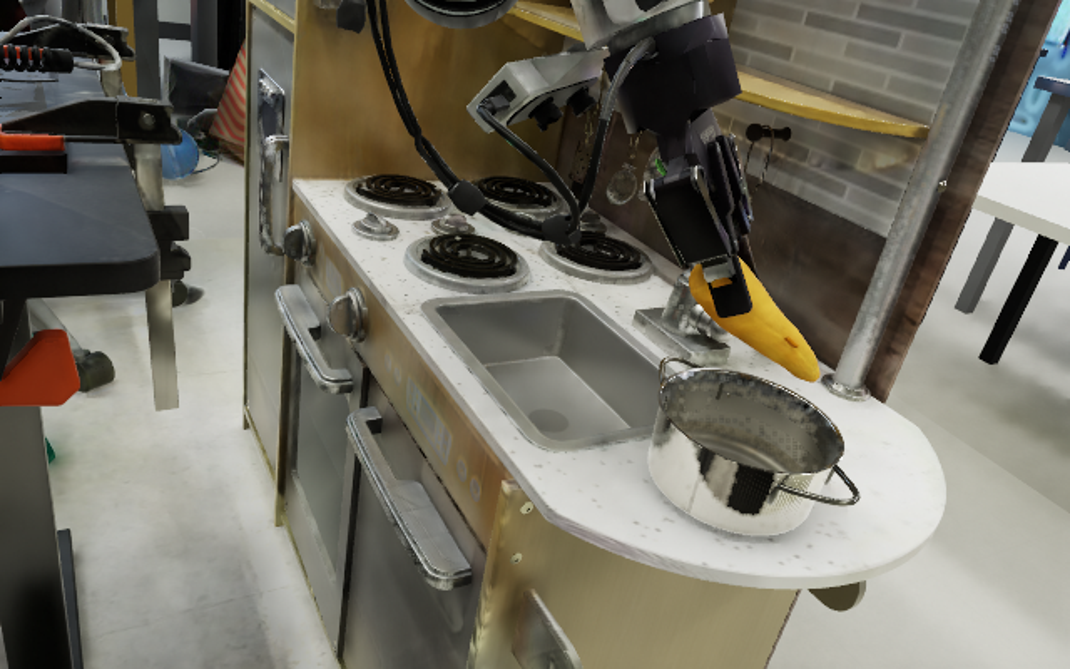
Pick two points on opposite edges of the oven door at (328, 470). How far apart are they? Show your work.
Real size ≈ 46.3 cm
Edge pixels: (320, 292), (337, 657)
Apparent size = √((337 - 320)² + (657 - 292)²) = 365 px
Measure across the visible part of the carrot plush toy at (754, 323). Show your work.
Real size ≈ 3.2 cm
Edge pixels: (737, 337), (777, 306)
Apparent size = √((777 - 737)² + (337 - 306)²) = 51 px
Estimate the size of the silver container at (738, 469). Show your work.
Real size ≈ 13.0 cm
Edge pixels: (653, 431), (850, 480)
Apparent size = √((850 - 653)² + (480 - 431)²) = 203 px
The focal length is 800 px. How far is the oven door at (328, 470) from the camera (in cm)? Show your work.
Distance from the camera = focal length · real size / apparent size = 800 · 46.3 / 365 = 101.5 cm
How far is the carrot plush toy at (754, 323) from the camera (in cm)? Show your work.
Distance from the camera = focal length · real size / apparent size = 800 · 3.2 / 51 = 50.2 cm
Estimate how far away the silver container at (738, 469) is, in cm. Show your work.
Distance from the camera = focal length · real size / apparent size = 800 · 13.0 / 203 = 51.2 cm
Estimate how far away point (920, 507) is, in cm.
60.0
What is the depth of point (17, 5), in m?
1.188
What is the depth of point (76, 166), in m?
0.533
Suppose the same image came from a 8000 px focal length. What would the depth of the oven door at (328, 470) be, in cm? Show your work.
Distance from the camera = focal length · real size / apparent size = 8000 · 46.3 / 365 = 1014.8 cm
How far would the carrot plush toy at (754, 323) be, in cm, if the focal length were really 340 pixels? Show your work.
Distance from the camera = focal length · real size / apparent size = 340 · 3.2 / 51 = 21.3 cm
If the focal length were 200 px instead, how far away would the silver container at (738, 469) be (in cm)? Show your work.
Distance from the camera = focal length · real size / apparent size = 200 · 13.0 / 203 = 12.8 cm
